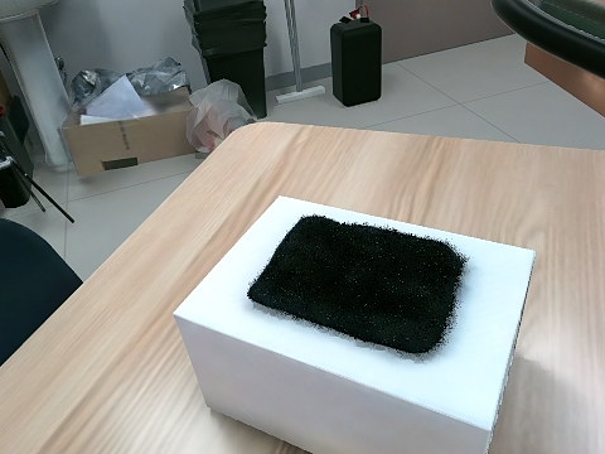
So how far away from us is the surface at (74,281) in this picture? Approx. 43.7 centimetres
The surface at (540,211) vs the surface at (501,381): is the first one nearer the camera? No
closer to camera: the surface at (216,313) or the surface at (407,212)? The surface at (216,313)
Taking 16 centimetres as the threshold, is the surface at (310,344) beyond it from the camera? Yes
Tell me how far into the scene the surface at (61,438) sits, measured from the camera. Approx. 29.9 centimetres
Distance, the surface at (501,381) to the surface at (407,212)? Approx. 24.0 centimetres
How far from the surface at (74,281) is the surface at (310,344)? Approx. 27.8 centimetres
